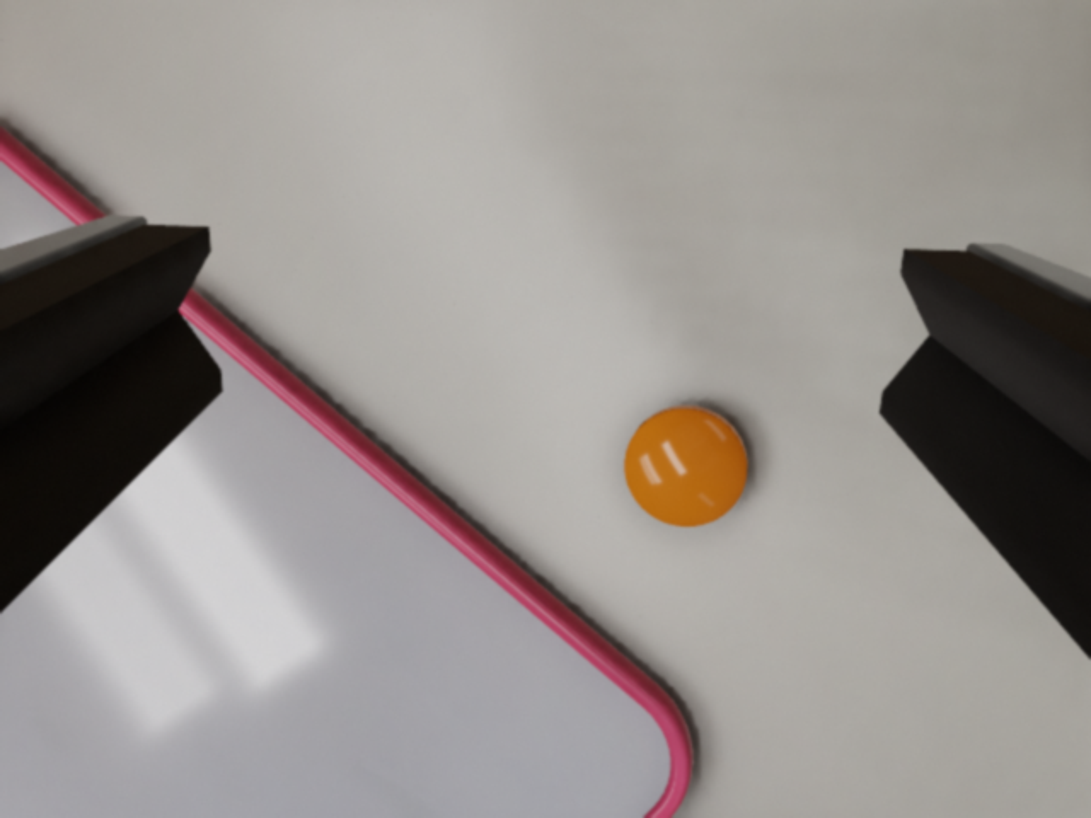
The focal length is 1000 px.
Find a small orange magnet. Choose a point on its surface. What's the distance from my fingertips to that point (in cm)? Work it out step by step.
Where the fingertips would meet: at (553, 297), depth ~ 13.0 cm
Small orange magnet: at (689, 484), depth ~ 24.1 cm
Forward = object depth - fingertip depth = 24.1 - 13.0 = 11.1 cm
Right of the fingertips ~ 3.4 cm
Down from the fingertips ~ 3.3 cm
Total distance = sqrt(forward**2 + right**2 + down**2) = sqrt(11.1**2 + 3.4**2 + 3.3**2) = 12.1 cm
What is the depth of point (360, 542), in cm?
26.7
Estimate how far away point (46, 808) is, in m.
0.307
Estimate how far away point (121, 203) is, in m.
0.271
